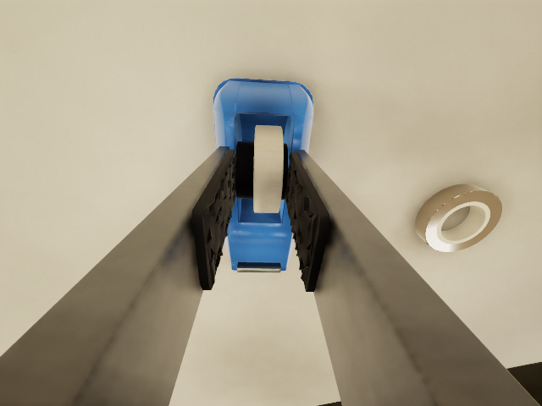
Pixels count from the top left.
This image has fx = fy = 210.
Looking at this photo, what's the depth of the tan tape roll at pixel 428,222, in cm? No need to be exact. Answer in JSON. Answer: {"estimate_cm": 15}
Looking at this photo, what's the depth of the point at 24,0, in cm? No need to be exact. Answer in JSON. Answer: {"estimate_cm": 10}
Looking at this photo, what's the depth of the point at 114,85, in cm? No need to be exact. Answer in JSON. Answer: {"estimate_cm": 11}
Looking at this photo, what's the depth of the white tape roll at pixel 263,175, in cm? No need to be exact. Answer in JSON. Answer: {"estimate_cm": 8}
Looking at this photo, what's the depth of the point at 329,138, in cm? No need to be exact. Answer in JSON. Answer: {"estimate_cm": 13}
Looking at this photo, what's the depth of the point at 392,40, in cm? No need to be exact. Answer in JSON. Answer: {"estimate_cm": 11}
